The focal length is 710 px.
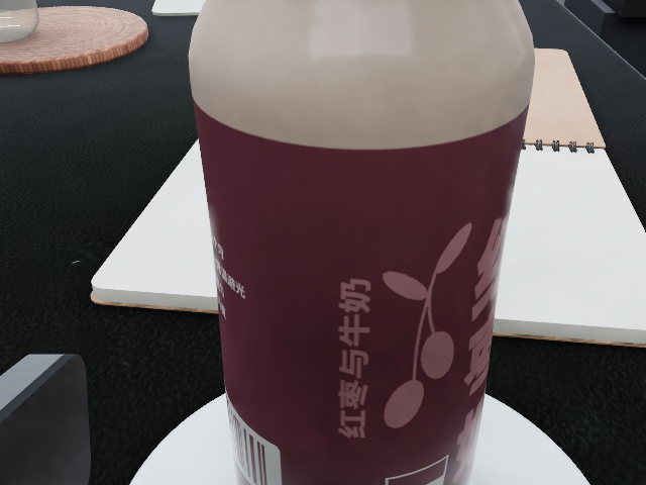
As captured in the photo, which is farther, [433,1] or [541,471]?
[541,471]

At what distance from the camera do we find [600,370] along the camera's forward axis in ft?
0.770

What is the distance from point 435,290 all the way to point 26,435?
0.061 m

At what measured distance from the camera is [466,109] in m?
0.095

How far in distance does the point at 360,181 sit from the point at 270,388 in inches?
1.83

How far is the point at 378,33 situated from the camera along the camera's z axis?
0.297 ft

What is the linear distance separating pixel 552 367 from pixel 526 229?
77 millimetres

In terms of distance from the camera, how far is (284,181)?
3.96 inches

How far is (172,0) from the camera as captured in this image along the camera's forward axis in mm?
656

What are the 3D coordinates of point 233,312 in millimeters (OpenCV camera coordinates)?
(-16, 12, 125)

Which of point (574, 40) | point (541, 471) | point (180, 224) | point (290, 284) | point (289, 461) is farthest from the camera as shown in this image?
point (574, 40)

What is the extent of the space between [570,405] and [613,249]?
0.088 m

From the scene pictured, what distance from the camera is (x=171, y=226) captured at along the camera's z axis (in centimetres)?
30.0

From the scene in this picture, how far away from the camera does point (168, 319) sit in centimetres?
25.8

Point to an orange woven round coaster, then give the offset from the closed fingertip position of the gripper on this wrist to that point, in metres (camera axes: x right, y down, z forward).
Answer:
(86, 30), offset (-0.190, -0.188, 0.436)

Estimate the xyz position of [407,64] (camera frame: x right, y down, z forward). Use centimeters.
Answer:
(1.1, -2.3, 9.1)

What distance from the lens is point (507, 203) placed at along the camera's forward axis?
11.6 cm

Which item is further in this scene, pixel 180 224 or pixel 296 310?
pixel 180 224
